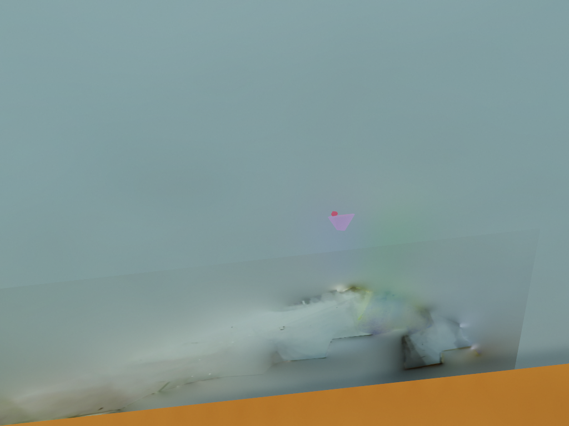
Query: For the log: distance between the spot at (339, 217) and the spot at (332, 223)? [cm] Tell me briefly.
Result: Measured in 3D, the distance from the spot at (339, 217) to the spot at (332, 223) is 6 cm.
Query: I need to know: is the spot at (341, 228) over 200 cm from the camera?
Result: yes
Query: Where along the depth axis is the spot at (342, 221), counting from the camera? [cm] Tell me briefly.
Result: Relative to the camera, the spot at (342, 221) sits at a depth of 367 cm.
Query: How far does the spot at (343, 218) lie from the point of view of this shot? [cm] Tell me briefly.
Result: The camera sees the spot at (343, 218) at a depth of 366 cm.
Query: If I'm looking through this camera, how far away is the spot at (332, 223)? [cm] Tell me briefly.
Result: Relative to the camera, the spot at (332, 223) sits at a depth of 369 cm.
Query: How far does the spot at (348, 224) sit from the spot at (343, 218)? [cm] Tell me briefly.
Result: distance from the spot at (343, 218) to the spot at (348, 224) is roughly 6 cm
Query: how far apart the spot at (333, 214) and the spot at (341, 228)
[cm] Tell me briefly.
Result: Taking depth into account, the spot at (333, 214) and the spot at (341, 228) are 10 cm apart.
